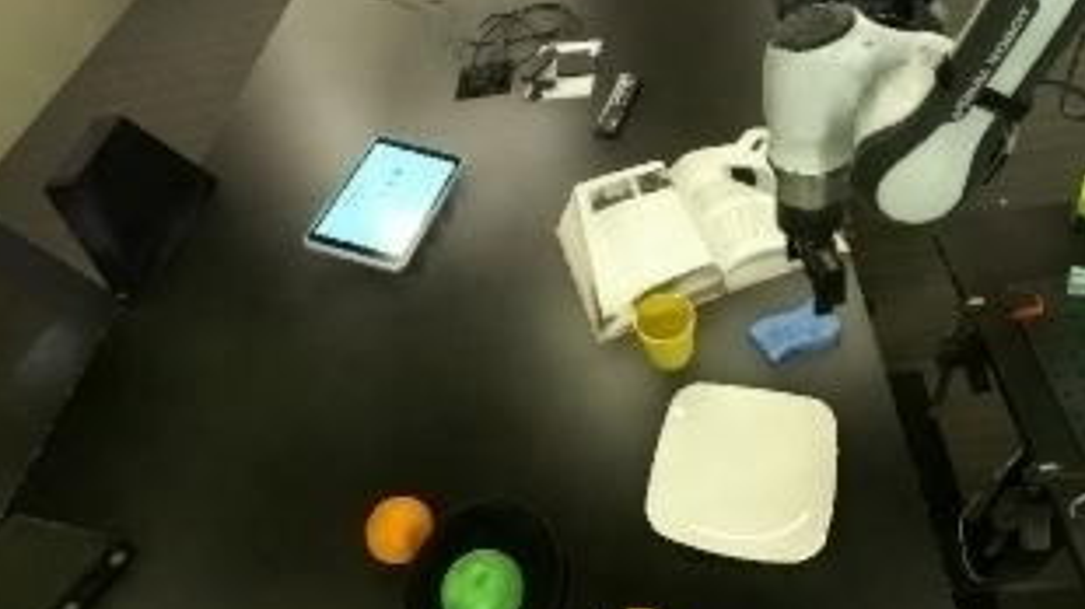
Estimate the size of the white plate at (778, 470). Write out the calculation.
Real span ≈ 21.3 cm
Edge pixels: (654, 457), (835, 487)
Apparent span = sqrt((835 - 654)^2 + (487 - 457)^2) = 183 px
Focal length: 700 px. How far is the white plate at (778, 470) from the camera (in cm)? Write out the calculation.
Depth = focal length * real span / apparent span = 700 * 21.3 / 183 = 81.5 cm
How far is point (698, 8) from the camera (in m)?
1.51
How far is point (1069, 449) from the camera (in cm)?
76.5
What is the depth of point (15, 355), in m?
1.21
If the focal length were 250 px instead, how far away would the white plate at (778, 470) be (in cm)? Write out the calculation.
Depth = focal length * real span / apparent span = 250 * 21.3 / 183 = 29.1 cm
